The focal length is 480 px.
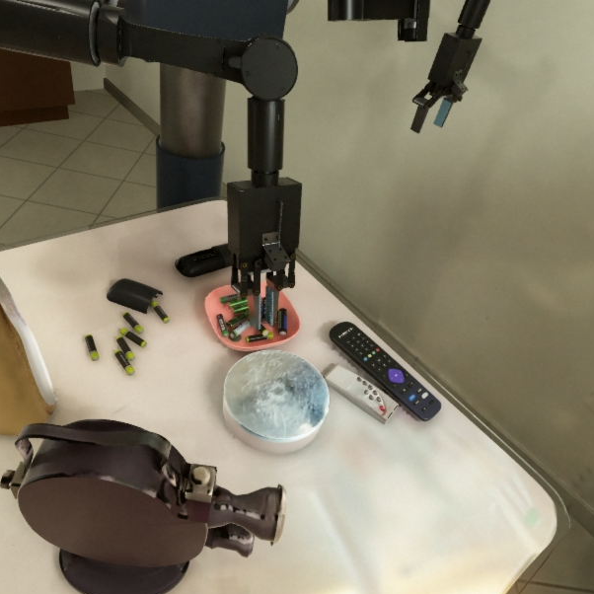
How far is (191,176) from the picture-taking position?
1.08 meters

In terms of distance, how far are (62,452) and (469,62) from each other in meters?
1.07

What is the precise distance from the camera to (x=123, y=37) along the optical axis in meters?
0.51

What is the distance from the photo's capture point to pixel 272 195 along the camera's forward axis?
63.2 cm

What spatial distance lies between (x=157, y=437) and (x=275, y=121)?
0.40 m

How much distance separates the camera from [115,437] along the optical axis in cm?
35.4

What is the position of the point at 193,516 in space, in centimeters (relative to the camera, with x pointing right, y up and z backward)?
(-8.3, -17.7, -39.2)

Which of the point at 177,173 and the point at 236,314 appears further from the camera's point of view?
the point at 177,173

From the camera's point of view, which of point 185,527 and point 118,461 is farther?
point 185,527

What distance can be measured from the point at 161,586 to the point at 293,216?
0.45 meters

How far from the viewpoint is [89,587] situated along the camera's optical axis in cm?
46.3

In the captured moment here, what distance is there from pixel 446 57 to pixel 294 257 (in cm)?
61.6

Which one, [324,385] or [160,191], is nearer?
[324,385]

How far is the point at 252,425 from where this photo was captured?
0.59m

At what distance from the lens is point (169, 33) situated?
0.51 meters

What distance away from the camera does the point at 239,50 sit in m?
0.52

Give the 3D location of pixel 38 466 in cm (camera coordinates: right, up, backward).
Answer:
(-19.5, -12.8, -36.7)
